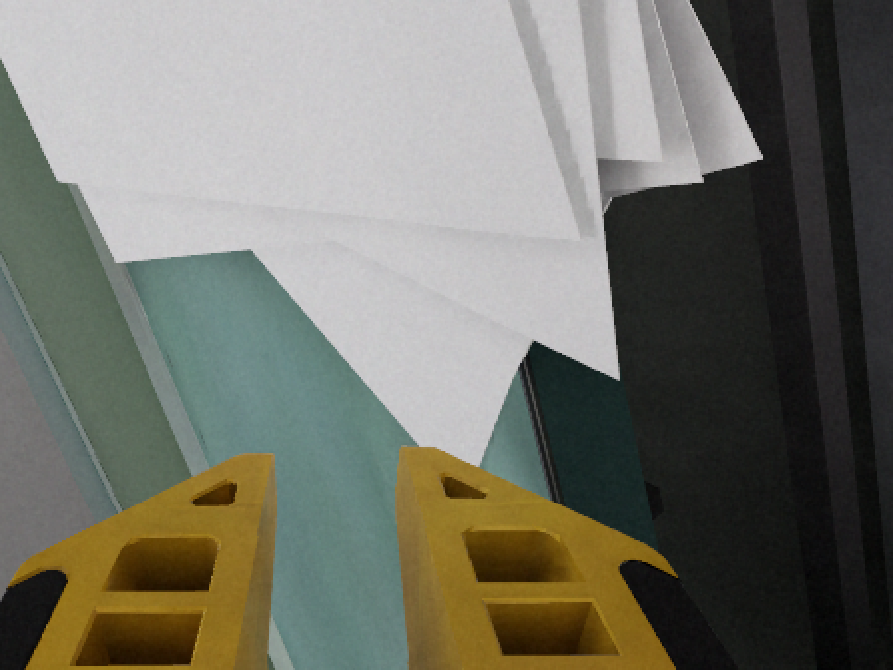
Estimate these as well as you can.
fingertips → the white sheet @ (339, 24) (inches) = 3.6
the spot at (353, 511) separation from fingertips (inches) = 8.5
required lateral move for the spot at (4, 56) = left
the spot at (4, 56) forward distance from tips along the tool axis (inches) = 12.8
